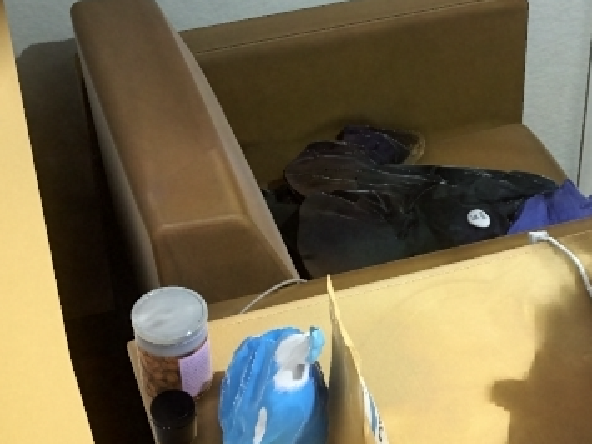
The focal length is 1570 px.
the jar @ 189,371 z distance from camera: 1.8 metres
depth reading for point 107,79: 2.2 metres
dist the jar @ 189,371 to point 577,132: 1.4 metres
greater camera distance (point 476,331, point 577,132): point 577,132
